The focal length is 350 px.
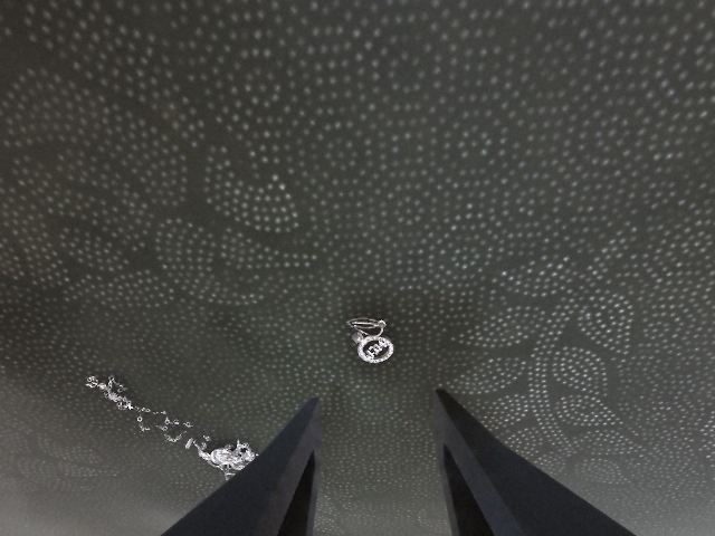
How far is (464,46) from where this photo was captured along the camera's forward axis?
3.09 inches

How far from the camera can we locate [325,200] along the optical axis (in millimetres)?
97

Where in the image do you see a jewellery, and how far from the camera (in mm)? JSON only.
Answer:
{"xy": [359, 337], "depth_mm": 121}

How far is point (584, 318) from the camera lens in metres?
0.120

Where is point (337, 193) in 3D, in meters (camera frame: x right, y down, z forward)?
(-0.005, -0.021, 0.096)

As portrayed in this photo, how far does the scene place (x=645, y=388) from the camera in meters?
0.139

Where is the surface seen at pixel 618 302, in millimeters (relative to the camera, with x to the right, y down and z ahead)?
(87, 11, 116)

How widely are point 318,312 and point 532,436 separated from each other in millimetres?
116

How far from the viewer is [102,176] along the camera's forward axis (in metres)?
0.097

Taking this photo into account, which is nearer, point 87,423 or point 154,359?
point 154,359

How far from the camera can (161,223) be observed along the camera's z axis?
0.104 m

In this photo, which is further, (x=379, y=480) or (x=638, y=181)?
(x=379, y=480)

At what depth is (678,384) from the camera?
0.448 ft

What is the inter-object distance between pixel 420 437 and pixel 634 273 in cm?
10.7

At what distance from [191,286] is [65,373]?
0.073m

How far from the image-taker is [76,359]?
0.437 ft

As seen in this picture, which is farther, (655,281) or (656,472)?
(656,472)

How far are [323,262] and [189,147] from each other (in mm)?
48
